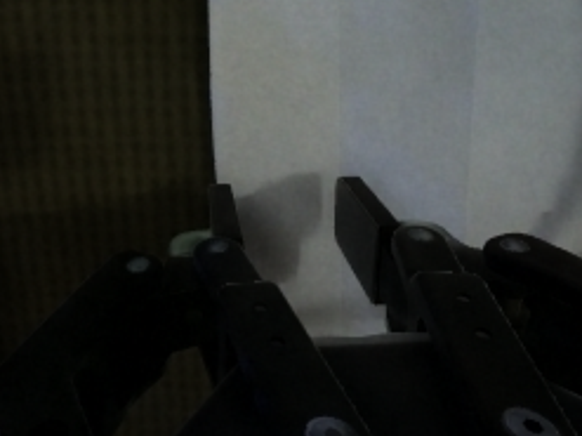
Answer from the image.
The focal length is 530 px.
Prompt: How far off is point <366, 196> from whoever took this picture? Use millimeters. Leave out the unit.
Response: 156

Prompt: Which is nearer in depth, point <203, 43> or point <128, 430>?
Response: point <203, 43>

Prompt: Along the camera's depth axis, how much farther is point <571, 232> than point <533, 83>? Use millimeters. Leave out the unit.
Response: 30

